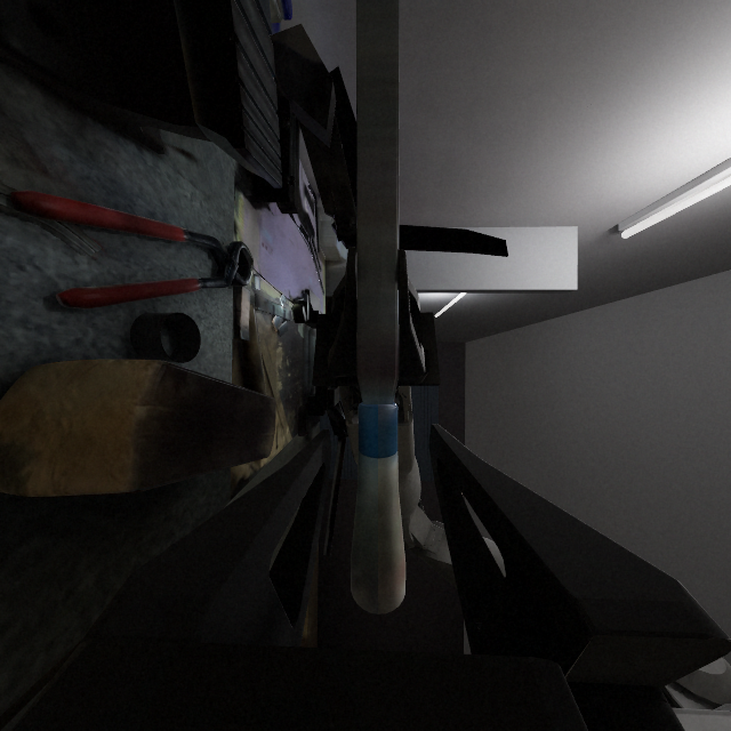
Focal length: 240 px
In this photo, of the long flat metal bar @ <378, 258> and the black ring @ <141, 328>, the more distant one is the black ring.
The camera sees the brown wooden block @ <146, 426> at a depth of 0.115 m.
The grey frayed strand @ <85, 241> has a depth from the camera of 0.148 m.
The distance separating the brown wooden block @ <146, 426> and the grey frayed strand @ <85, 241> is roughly 0.132 m.
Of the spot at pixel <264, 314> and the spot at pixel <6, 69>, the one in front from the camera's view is the spot at pixel <6, 69>.
